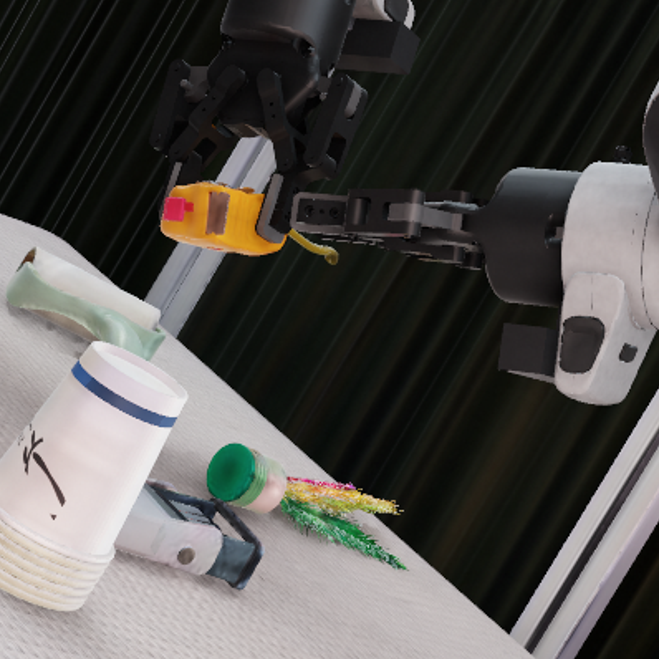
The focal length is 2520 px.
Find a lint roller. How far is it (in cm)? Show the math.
Position in the image: (108, 305)
Endpoints: (15, 271), (161, 344)
Span in the image = √((161 − 15)² + (344 − 271)²) = 163 px
Physical span ≈ 11.0 cm
Depth = focal length × physical span ÷ span in the image = 2520 × 11.0 ÷ 163 = 170.1 cm
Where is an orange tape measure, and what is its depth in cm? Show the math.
Position in the image: (219, 230)
Endpoints: (219, 251), (231, 187)
Span in the image = √((231 − 219)² + (251 − 187)²) = 65 px
Physical span ≈ 4.0 cm
Depth = focal length × physical span ÷ span in the image = 2520 × 4.0 ÷ 65 = 155.1 cm
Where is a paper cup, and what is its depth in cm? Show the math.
Position in the image: (60, 490)
Endpoints: (29, 420), (145, 478)
Span in the image = √((145 − 29)² + (478 − 420)²) = 130 px
Physical span ≈ 6.1 cm
Depth = focal length × physical span ÷ span in the image = 2520 × 6.1 ÷ 130 = 118.2 cm
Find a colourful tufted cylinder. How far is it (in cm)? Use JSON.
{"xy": [234, 474], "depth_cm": 154.1}
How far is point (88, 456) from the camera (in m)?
1.17
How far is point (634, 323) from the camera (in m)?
1.35
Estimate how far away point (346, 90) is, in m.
1.50
